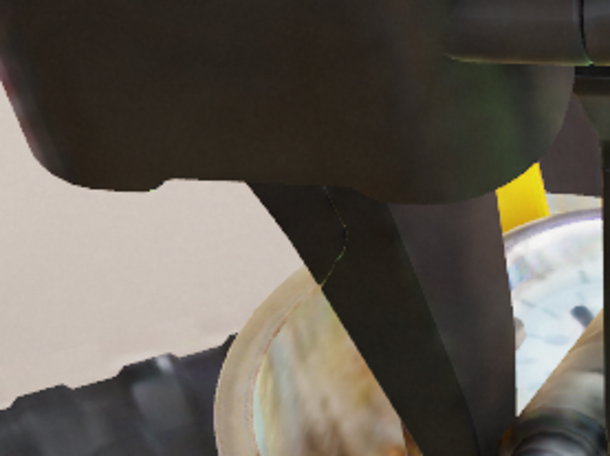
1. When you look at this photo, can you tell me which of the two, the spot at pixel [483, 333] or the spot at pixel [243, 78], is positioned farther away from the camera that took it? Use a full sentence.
Of the spot at pixel [483, 333] and the spot at pixel [243, 78], the one farther from the camera is the spot at pixel [483, 333].
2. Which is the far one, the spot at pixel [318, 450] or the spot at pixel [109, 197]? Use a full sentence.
Between the spot at pixel [318, 450] and the spot at pixel [109, 197], the greater distance from the camera belongs to the spot at pixel [109, 197].
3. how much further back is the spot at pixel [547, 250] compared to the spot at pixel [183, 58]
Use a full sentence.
The depth of the spot at pixel [547, 250] minus the depth of the spot at pixel [183, 58] comes out to 27.1 cm.
